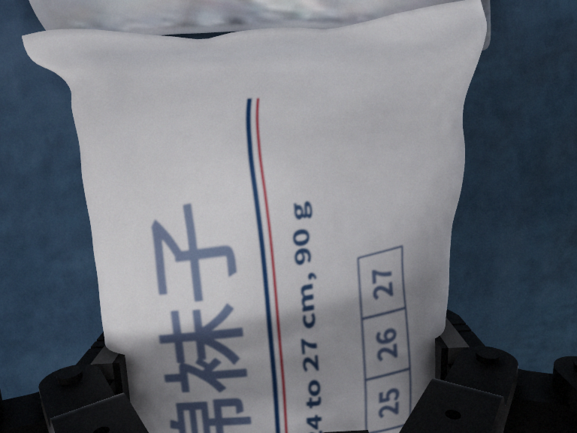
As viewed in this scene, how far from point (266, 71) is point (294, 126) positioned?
0.59 inches

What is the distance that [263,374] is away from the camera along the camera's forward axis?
11.0 centimetres

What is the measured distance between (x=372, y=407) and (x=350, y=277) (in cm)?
3.3

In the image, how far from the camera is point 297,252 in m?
0.10

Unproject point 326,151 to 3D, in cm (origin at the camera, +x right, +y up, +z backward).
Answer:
(0.8, 1.4, -10.2)

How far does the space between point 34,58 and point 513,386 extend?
0.422 feet

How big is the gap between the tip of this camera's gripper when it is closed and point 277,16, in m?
0.13

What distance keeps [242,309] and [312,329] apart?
0.02 meters

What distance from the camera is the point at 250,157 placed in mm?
101

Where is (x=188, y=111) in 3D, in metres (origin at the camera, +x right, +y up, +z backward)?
(-0.022, 0.023, -0.103)

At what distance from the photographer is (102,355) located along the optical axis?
4.42 inches

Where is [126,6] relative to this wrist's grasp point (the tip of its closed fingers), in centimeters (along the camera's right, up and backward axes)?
(-6.6, 12.2, -4.9)

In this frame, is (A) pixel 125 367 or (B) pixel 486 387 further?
(A) pixel 125 367

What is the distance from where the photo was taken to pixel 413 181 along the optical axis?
0.346ft

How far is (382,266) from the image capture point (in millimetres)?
108

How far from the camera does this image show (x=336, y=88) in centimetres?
10.5

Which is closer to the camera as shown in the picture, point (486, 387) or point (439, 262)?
point (486, 387)

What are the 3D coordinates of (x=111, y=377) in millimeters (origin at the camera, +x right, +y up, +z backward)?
(-41, -37, -109)

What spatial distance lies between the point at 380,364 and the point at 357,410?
0.041 ft

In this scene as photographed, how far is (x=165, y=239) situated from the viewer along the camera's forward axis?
0.10 m

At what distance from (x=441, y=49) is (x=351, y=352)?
7.4cm

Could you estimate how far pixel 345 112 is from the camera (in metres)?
0.10

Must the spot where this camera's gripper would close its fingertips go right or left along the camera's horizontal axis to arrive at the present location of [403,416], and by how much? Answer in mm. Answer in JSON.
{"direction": "right", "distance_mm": 29}

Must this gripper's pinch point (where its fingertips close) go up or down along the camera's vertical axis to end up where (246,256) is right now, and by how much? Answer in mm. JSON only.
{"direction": "up", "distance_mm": 26}
